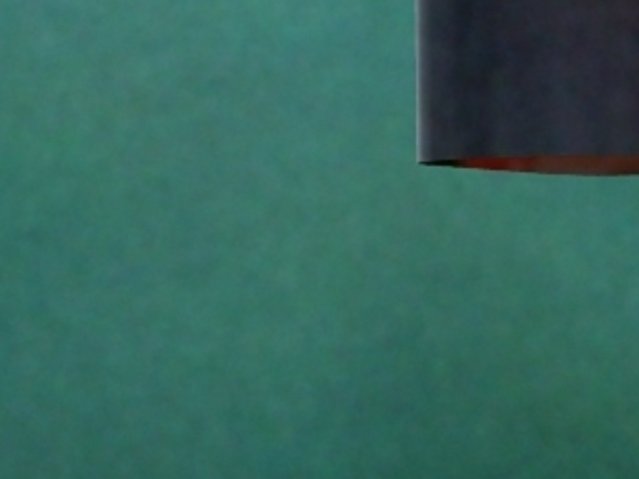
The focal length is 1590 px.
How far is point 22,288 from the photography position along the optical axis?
19.1 cm

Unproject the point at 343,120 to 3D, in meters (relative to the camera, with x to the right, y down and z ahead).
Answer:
(0.003, -0.016, 0.213)

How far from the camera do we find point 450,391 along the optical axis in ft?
0.616

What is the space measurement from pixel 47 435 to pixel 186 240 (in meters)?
0.032

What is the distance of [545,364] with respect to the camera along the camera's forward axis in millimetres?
192

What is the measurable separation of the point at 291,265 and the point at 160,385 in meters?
0.024

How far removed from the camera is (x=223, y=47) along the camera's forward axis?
0.220m

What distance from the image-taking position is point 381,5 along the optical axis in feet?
0.749

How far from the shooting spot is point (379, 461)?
7.13 inches

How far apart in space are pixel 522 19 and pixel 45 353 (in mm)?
145

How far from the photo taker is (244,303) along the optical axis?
193 mm

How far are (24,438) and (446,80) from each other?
0.451 ft

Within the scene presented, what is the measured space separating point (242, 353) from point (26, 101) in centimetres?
4.8

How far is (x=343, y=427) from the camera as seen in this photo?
18.3 centimetres

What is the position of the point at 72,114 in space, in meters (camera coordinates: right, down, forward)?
(-0.032, -0.016, 0.209)

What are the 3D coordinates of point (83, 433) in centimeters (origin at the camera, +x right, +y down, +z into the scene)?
(-2.6, 2.2, 18.0)

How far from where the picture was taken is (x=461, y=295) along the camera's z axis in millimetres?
197
